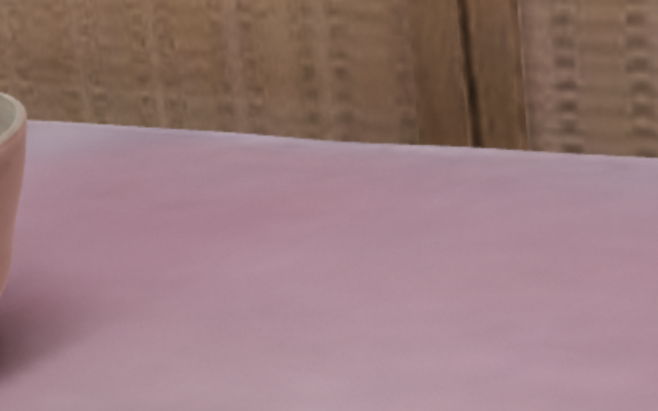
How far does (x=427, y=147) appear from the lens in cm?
57.6

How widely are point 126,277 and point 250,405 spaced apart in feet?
0.33

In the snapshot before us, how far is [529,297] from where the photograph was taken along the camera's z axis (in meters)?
0.44

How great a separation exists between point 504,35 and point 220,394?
491mm

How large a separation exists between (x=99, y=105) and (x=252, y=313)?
0.64 meters

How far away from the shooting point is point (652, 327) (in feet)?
1.34

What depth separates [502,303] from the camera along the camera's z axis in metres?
0.43

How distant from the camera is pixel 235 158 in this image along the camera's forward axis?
0.59 metres

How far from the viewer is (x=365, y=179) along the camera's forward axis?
547mm

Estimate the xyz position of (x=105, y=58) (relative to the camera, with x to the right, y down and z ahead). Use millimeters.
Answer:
(-128, -85, 1059)

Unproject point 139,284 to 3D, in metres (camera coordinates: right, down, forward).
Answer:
(-0.050, 0.021, 0.486)

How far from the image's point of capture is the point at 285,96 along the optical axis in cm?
97.8

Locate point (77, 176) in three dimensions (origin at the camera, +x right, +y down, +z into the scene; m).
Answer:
(-0.081, -0.010, 0.595)

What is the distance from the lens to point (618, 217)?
48.0 centimetres

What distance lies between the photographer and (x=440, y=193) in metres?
0.52
